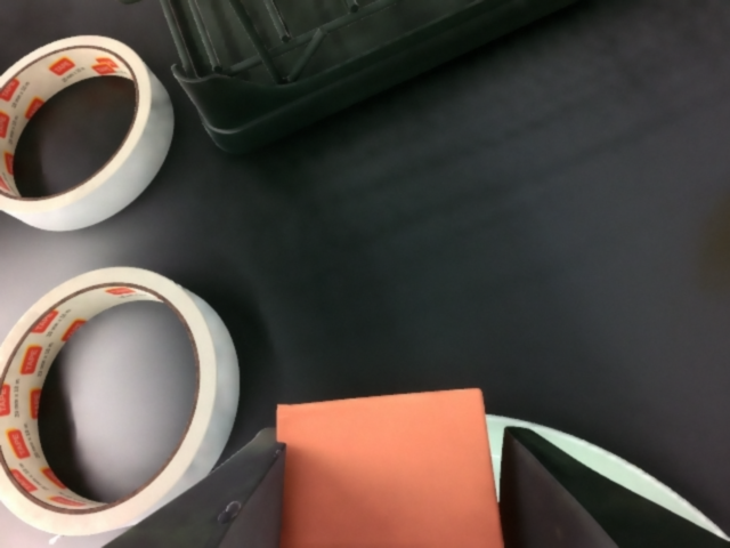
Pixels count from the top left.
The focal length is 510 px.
Is it the case that the black dish rack located at (x=361, y=14) is closer to the camera than the white tape roll located at (x=192, y=456)? (yes/no)
No.

Quick sanity check: pixel (x=638, y=319) more than 13 inches out from the camera? (yes/no)
No.

What's the z-distance of pixel (x=78, y=79) from the camera (inches)?
9.9

Tell me how far into the scene pixel (x=574, y=235) sits, measured from the camera. [inches]
7.2

Pixel (x=16, y=162) is how far from the camera (inches)?
9.6

So how far away from us is pixel (x=659, y=50) in this picture (inches)?
7.9

